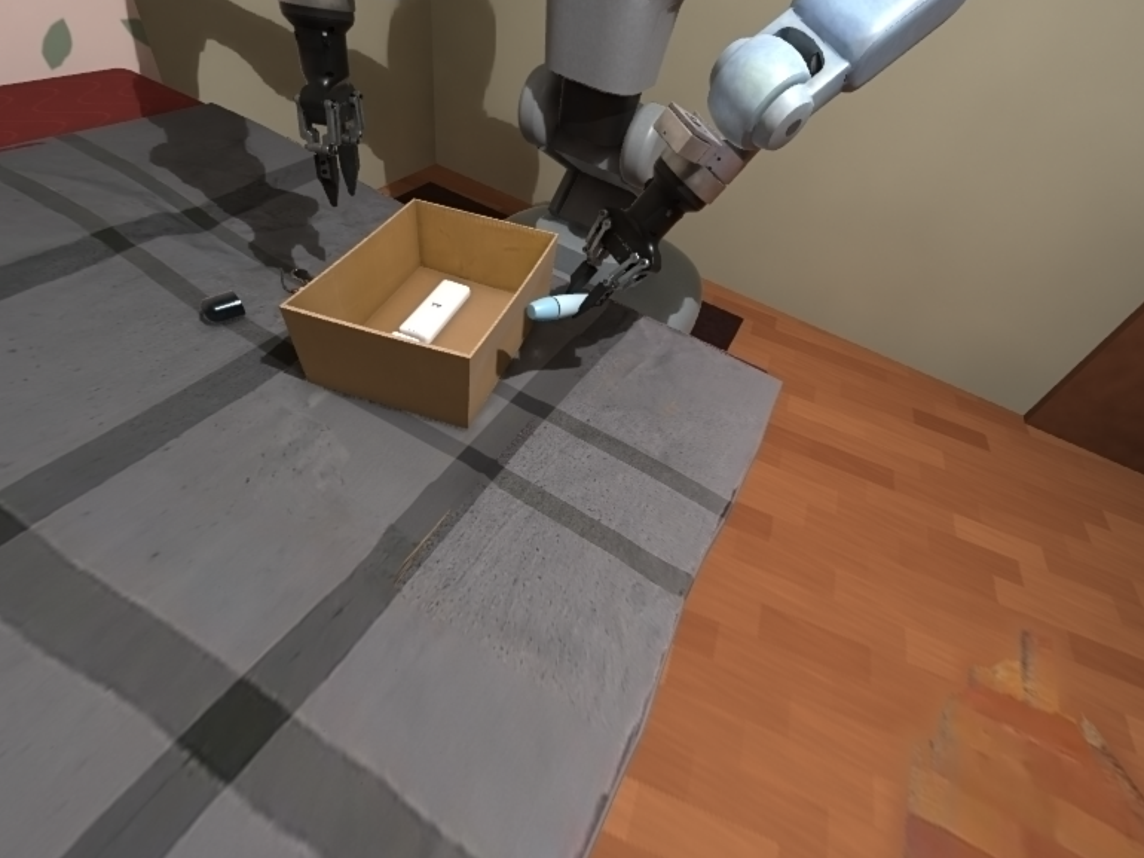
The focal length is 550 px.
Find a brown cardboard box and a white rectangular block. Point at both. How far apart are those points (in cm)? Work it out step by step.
Brown cardboard box: pixel (430, 237), depth ≈ 84.1 cm
White rectangular block: pixel (431, 320), depth ≈ 77.0 cm
Offset in the image plane ≈ 14.1 cm
Depth offset = 84.1 − 77.0 = 7.1 cm
Total distance = √(offset in the image plane² + depth offset²) = √(14.1² + 7.1²) = 15.8 cm
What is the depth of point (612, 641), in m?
0.532
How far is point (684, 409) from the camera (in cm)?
77.8
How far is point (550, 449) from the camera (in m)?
0.679
